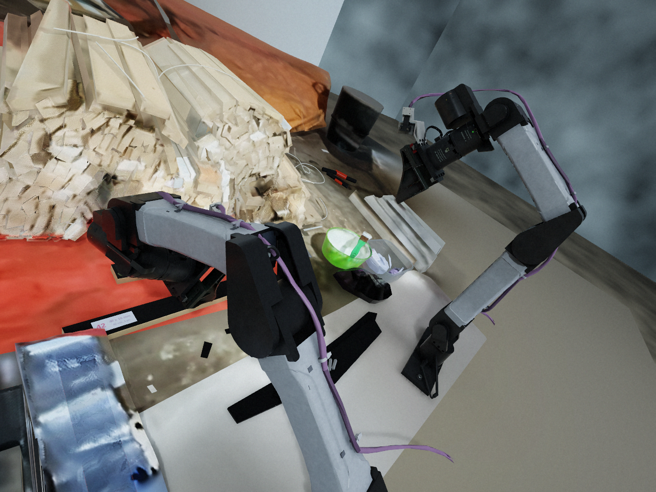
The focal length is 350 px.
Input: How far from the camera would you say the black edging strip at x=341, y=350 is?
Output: 74.7 cm
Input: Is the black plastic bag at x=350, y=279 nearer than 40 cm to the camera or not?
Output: no
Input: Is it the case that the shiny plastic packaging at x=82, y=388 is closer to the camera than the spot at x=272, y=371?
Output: no
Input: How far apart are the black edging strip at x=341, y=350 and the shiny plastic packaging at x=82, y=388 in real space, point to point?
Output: 45.8 cm
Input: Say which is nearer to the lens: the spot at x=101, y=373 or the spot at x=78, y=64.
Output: the spot at x=101, y=373
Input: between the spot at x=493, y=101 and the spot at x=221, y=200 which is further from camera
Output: the spot at x=221, y=200
